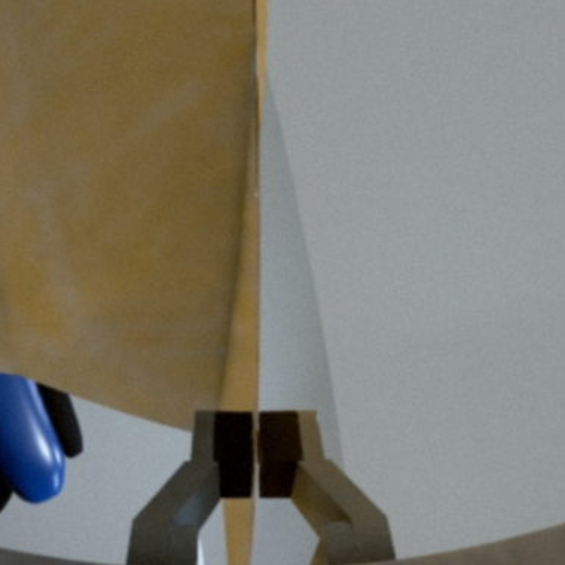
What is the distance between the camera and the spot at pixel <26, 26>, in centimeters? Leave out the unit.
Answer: 21.7
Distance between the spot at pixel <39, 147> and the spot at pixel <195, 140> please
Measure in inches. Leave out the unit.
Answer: 4.5
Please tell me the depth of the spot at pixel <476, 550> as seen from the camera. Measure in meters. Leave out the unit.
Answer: 0.071
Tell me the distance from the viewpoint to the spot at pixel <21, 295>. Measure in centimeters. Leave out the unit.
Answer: 31.1
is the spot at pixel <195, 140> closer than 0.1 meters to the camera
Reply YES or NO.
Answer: NO
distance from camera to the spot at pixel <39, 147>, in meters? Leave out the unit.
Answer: 0.255
